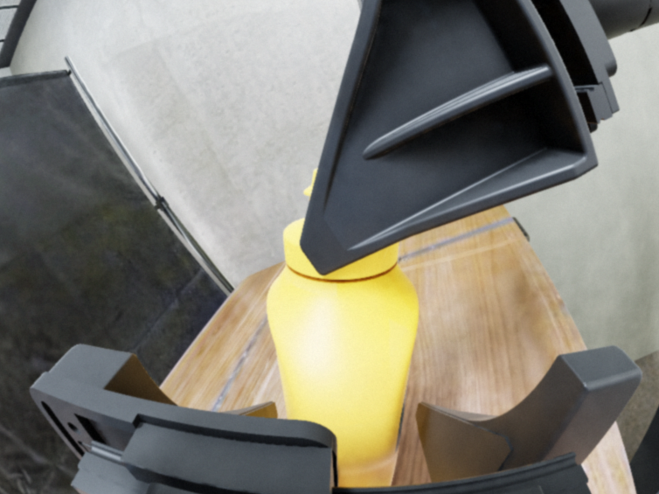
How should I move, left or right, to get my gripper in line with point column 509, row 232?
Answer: Right!
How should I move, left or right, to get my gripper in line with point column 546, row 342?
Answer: Right!
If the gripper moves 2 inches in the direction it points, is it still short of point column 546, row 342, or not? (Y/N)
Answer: Y
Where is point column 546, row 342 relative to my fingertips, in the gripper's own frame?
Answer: Right: 7.5 inches, down: 1.5 inches and forward: 3.6 inches
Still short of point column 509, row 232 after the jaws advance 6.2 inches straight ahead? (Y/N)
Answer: Y
